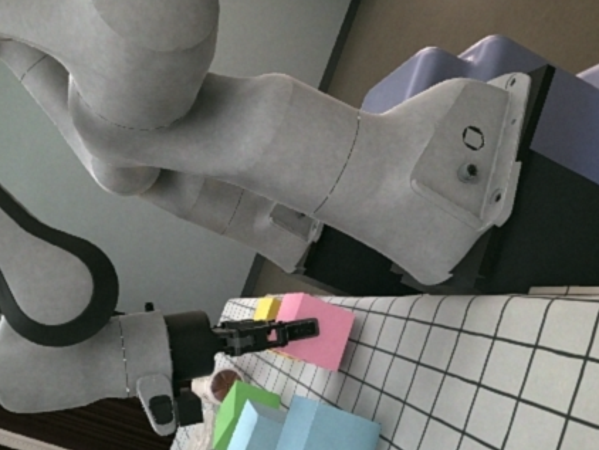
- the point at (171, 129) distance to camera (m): 0.532
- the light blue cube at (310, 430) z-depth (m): 0.548
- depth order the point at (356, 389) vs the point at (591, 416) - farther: point at (356, 389)
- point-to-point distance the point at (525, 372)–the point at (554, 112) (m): 0.513
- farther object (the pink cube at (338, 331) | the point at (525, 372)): pink cube at (338, 331)
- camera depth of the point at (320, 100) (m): 0.529
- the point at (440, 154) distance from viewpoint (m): 0.538
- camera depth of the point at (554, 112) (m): 0.829
